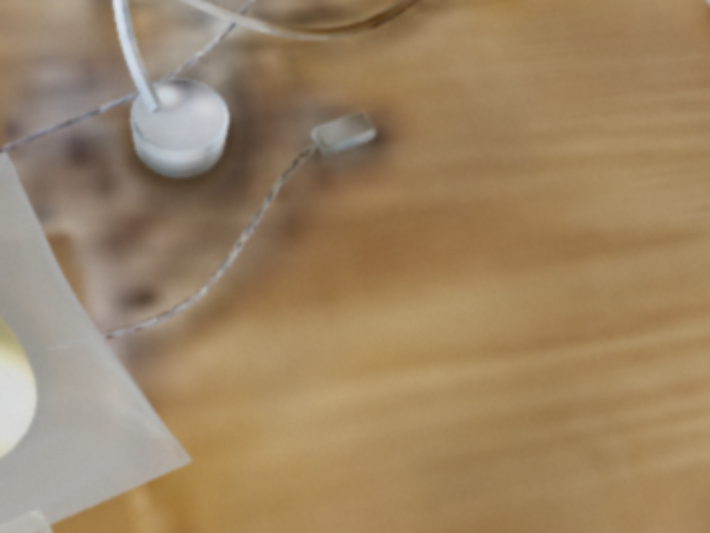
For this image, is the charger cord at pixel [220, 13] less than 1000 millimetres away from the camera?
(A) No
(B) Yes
B
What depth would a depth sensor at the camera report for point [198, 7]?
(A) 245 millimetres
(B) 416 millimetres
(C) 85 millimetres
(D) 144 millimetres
B
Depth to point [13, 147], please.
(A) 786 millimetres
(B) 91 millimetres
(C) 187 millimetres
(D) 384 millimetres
D
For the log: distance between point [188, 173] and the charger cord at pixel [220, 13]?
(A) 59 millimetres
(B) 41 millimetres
A
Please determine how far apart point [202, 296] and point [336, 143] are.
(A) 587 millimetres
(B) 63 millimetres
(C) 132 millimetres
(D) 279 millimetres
B
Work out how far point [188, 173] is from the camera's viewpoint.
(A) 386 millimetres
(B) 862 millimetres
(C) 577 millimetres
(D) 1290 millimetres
A
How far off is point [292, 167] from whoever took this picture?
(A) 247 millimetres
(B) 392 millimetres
B
